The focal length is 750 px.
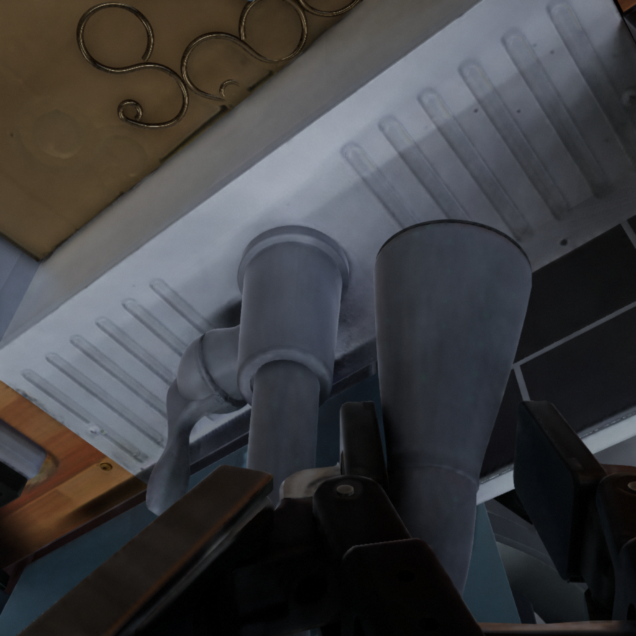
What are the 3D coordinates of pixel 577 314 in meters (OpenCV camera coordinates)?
(0.105, -0.001, 0.303)

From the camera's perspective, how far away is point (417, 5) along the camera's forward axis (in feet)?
1.028

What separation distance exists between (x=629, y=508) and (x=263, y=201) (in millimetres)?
228

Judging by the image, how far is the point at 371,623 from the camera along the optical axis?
0.087 meters

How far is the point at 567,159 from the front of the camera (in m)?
0.305

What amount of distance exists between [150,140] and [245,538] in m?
0.333

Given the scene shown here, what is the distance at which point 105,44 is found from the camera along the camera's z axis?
14.47 inches

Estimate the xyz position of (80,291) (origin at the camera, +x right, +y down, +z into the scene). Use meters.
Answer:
(-0.110, -0.012, 0.348)

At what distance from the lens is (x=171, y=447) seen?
28.8cm

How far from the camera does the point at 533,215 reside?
1.054 feet

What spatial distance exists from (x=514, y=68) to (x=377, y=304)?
15.2cm

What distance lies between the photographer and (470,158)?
30.7 cm

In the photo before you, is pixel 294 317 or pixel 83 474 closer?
pixel 294 317

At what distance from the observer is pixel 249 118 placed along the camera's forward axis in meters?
0.364

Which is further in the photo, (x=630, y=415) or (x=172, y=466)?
(x=172, y=466)

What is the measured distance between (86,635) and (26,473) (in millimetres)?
352

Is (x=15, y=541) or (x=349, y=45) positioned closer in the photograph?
(x=349, y=45)
